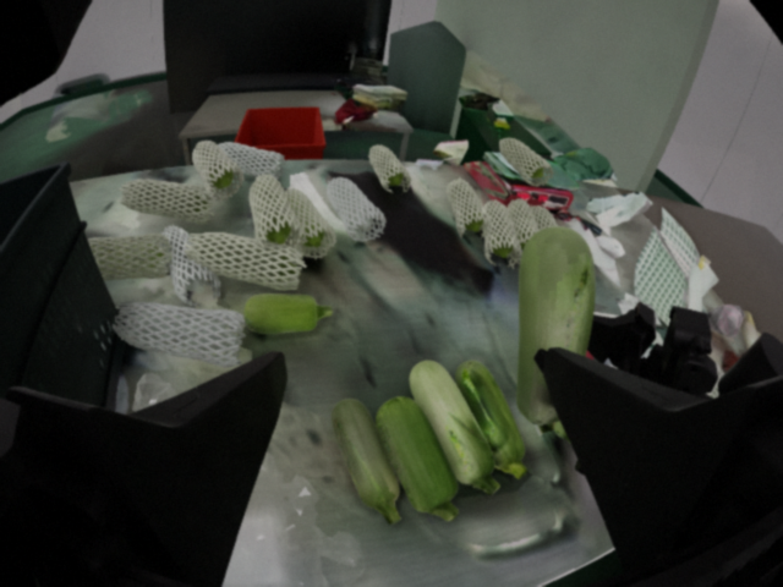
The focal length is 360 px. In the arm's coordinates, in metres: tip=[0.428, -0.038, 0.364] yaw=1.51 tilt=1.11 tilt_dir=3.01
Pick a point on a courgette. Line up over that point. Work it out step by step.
Courgette: pixel (549, 267)
Where the gripper would land: (354, 536)
Error right in the image ≈ 0.111 m
Error up in the image ≈ 0.121 m
Image right, in the arm's axes = (cos(yaw), sin(yaw)) = (cos(1.51), sin(1.51)) = (0.061, 0.998)
Image up, in the arm's axes = (-sin(yaw), cos(yaw)) = (-0.998, 0.061)
Move = error right × image right + error up × image up = 0.111 × (0.061, 0.998) + 0.121 × (-0.998, 0.061) = (-0.114, 0.118) m
New position = tip + move = (0.428, -0.038) + (-0.114, 0.118) = (0.314, 0.080) m
Distance to move = √((-0.114)² + 0.118²) = 0.164 m
Lined up before the move (within 0.02 m)? 0.164 ≥ 0.02, so no
